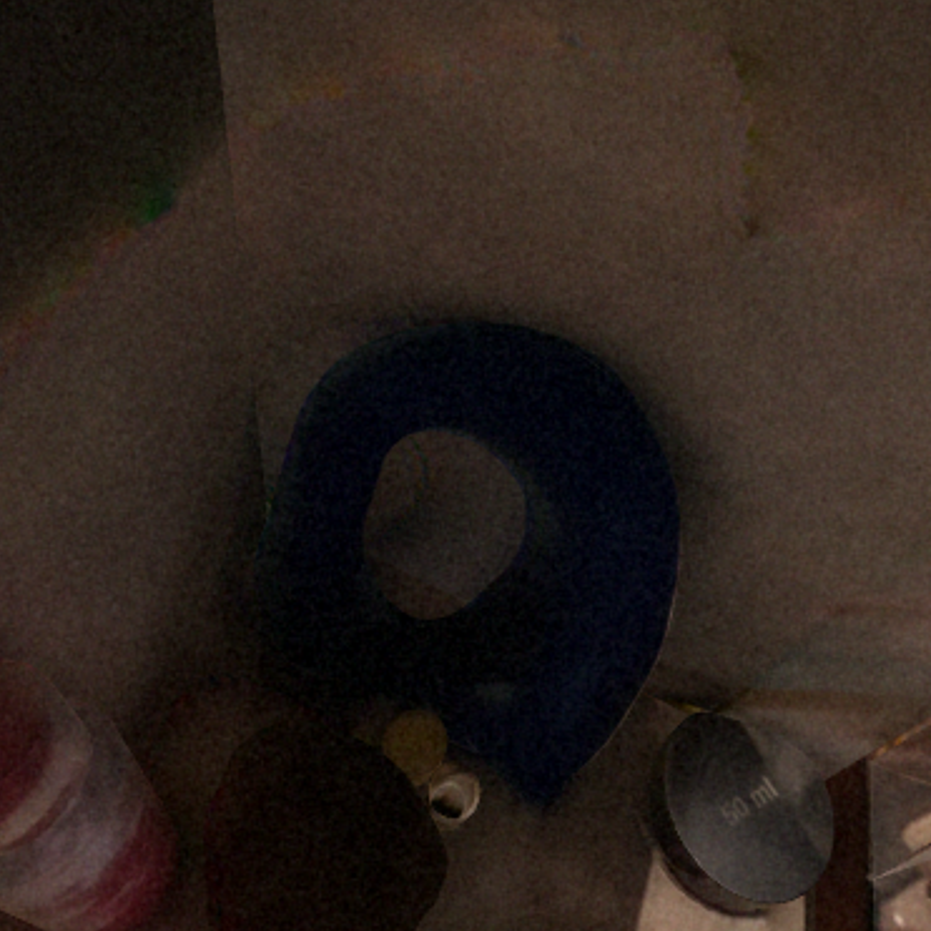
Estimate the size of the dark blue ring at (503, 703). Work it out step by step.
Actual size: about 15.3 cm
Edges: (293, 422), (664, 637)
Size in the image = sqrt((664 - 293)^2 + (637 - 422)^2) = 429 px
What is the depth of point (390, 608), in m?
0.297
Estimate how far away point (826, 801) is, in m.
0.302
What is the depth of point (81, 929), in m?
0.217
